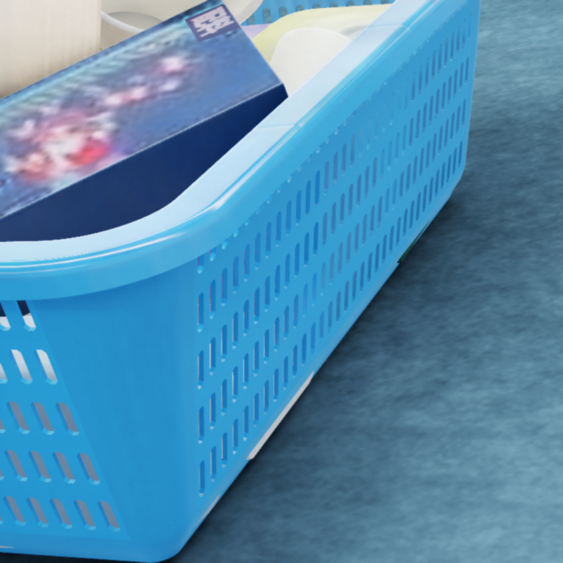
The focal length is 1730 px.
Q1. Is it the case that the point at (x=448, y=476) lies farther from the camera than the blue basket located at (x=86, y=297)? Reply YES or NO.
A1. YES

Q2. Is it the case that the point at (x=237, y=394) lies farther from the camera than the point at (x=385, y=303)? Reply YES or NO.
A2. NO

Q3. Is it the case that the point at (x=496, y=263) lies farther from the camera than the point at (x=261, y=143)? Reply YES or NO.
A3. YES

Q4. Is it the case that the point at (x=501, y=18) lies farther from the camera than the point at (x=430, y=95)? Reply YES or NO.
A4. YES

